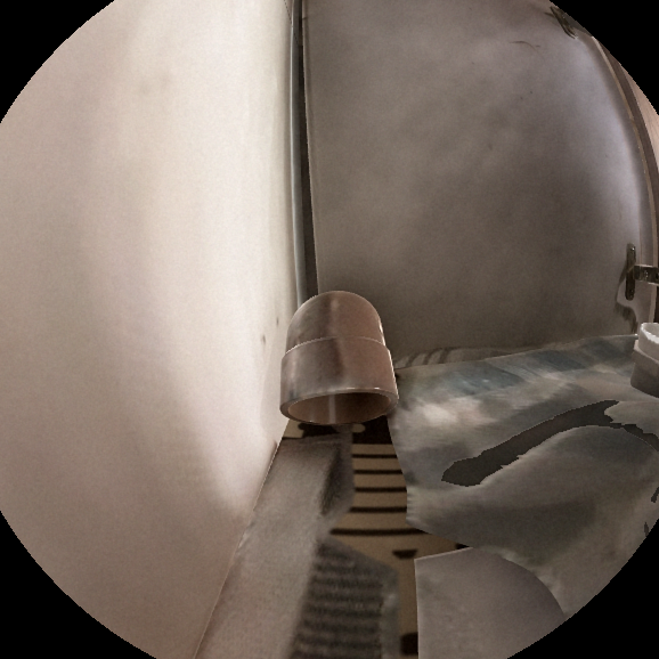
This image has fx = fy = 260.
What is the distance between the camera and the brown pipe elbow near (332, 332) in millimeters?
The estimated depth of the brown pipe elbow near (332, 332) from the camera is 74 millimeters.
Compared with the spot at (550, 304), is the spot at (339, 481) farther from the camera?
no
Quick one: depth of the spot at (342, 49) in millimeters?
The spot at (342, 49) lies at roughly 94 millimeters from the camera.
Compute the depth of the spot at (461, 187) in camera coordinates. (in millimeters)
Along the camera's viewing axis, the spot at (461, 187) is 112 millimeters out.
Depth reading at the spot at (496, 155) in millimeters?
The spot at (496, 155) lies at roughly 104 millimeters from the camera.
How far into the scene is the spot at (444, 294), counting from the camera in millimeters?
Seen from the camera, the spot at (444, 294) lies at a depth of 126 millimeters.
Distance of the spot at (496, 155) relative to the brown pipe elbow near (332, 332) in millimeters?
The straight-line distance between the brown pipe elbow near (332, 332) and the spot at (496, 155) is 137 millimeters.
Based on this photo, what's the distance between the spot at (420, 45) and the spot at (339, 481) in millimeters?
The vector from the spot at (420, 45) to the spot at (339, 481) has a length of 229 millimeters.
